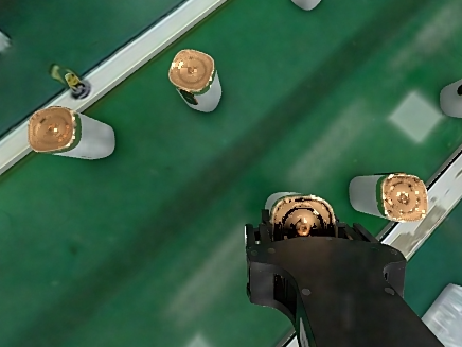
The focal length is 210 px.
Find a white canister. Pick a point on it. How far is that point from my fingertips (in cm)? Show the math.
Where the fingertips would meet: pixel (296, 221), depth ≈ 18.7 cm
White canister: pixel (95, 141), depth ≈ 26.1 cm
Ahead = object depth − fingertip depth = 26.1 − 18.7 = 7.4 cm
Right of the fingertips ≈ -23.0 cm
Down from the fingertips ≈ -7.1 cm
Total distance = √(ahead² + right² + down²) = √(7.4² + (-23.0)² + (-7.1)²) = 25.2 cm
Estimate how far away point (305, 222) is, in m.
0.16
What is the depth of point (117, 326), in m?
0.26
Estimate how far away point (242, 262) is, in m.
0.28
